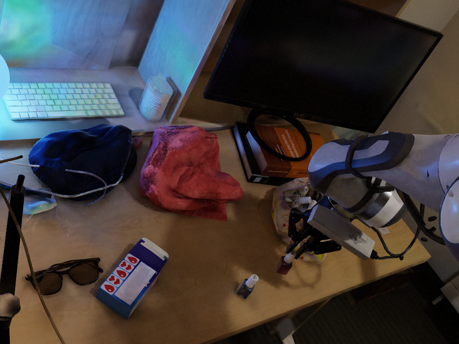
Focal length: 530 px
Verify: width of the blue box at (123, 293) > 0.06 m? Yes or no?

no

depth from camera for the blue box at (123, 293)

0.97 m

Length of the white keyboard?

0.28 m

What is the direct line distance between the monitor at (262, 60) and the nail polish at (303, 200)?

0.36 m

